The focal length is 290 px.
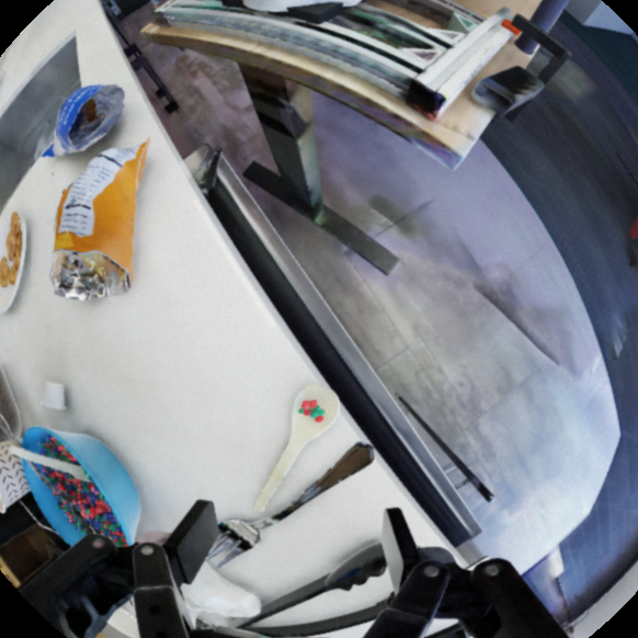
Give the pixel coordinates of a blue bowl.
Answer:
(110, 487)

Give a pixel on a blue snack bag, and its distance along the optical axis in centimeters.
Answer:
(77, 123), 23.9 centimeters

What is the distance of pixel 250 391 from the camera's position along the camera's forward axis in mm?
226

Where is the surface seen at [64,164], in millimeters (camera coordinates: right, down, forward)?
(-356, -209, 243)

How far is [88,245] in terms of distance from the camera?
16.6 cm

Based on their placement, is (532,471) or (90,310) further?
(532,471)

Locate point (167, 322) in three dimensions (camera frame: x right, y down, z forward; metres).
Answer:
(-0.135, 0.004, 0.231)

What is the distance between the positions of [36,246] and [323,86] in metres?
0.422

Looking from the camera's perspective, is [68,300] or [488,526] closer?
[68,300]

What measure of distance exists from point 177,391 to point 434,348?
40.23 inches

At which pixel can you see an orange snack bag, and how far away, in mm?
(83, 265), 225 mm

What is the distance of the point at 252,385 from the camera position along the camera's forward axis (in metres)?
0.226

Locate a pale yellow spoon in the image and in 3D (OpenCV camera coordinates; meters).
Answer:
(295, 444), at (-0.020, 0.102, 0.217)

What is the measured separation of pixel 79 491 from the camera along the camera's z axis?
7.71 inches

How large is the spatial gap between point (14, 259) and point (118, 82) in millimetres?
295

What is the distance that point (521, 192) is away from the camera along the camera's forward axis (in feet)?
3.444

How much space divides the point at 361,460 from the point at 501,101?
39.3 cm

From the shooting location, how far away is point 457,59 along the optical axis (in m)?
0.202

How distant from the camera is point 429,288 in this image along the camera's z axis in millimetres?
1071

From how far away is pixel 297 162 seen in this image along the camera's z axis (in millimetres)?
553
